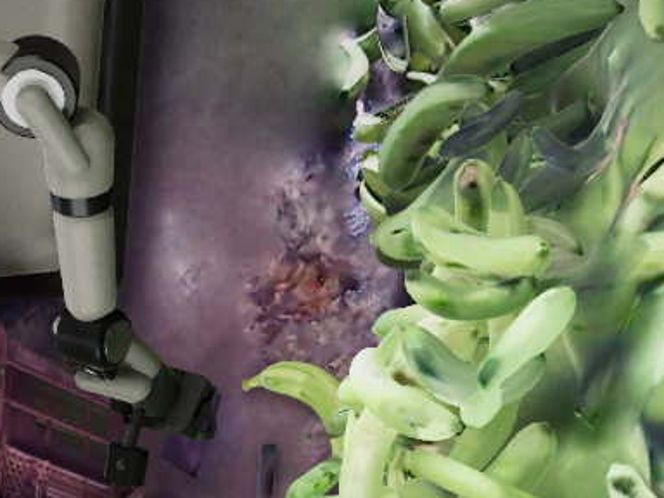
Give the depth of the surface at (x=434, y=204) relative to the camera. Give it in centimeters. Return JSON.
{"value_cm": 244}

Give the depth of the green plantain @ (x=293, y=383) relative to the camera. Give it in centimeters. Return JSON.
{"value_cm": 296}

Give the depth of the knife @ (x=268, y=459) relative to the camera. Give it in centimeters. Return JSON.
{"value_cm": 297}

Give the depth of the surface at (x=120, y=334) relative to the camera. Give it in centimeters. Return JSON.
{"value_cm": 279}

